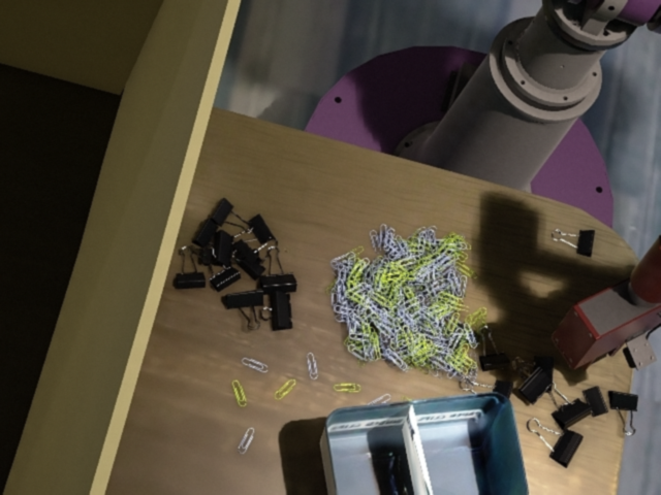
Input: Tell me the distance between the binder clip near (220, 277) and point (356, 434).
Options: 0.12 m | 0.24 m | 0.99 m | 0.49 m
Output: 0.24 m
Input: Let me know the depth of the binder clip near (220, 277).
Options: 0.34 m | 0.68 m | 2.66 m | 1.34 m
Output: 1.34 m
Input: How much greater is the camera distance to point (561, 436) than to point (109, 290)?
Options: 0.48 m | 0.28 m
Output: 0.48 m
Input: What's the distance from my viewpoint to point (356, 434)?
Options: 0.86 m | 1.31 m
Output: 1.31 m
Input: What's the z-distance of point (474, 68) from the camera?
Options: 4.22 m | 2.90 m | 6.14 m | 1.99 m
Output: 1.99 m
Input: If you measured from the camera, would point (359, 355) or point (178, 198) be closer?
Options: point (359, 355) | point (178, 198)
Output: point (178, 198)
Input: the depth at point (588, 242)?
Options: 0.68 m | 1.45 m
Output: 1.45 m
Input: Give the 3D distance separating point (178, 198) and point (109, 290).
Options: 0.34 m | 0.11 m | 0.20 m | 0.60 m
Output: 0.20 m
